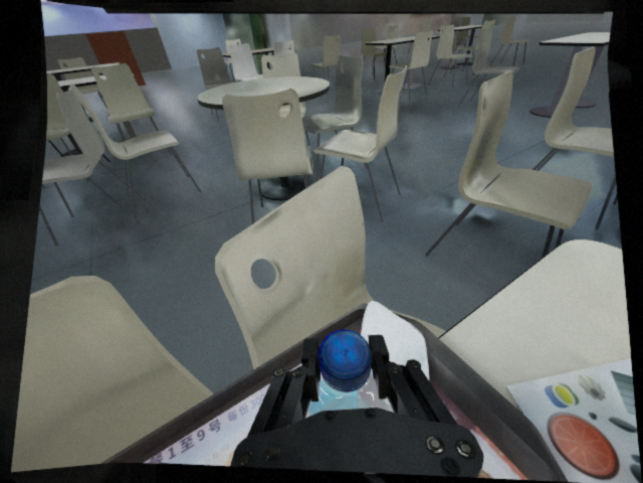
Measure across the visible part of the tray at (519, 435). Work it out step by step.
Actual span ≈ 4.4 cm
Edges: (463, 413), (491, 386)
Span in the image = √((491 − 463)² + (413 − 386)²) = 39 px
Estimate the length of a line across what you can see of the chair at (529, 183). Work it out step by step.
Actual span ≈ 51.9 cm
Edges: (464, 162), (586, 202)
Span in the image = √((586 − 464)² + (202 − 162)²) = 128 px
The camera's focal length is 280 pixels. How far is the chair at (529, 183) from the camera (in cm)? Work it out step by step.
Distance = focal length × actual span / span in the image = 280 × 51.9 / 128 = 113.5 cm
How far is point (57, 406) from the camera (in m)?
0.40
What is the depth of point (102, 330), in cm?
38.7
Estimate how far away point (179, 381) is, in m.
0.49
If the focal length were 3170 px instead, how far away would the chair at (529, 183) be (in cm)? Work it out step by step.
Distance = focal length × actual span / span in the image = 3170 × 51.9 / 128 = 1285.3 cm
